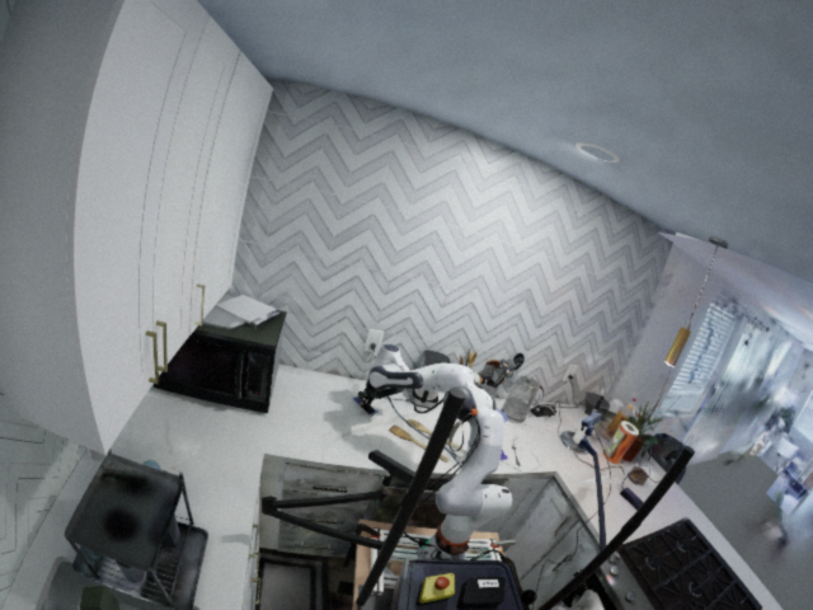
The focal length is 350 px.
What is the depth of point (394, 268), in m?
1.630
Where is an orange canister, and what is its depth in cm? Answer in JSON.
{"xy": [616, 450], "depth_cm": 160.7}
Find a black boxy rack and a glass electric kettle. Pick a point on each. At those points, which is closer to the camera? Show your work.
Black boxy rack: at (114, 497), depth ~ 52.6 cm
Glass electric kettle: at (524, 389), depth ~ 177.3 cm
Compare the depths: 52.6 < 177.3
Closer: black boxy rack
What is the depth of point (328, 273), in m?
1.586
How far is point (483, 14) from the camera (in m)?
0.443
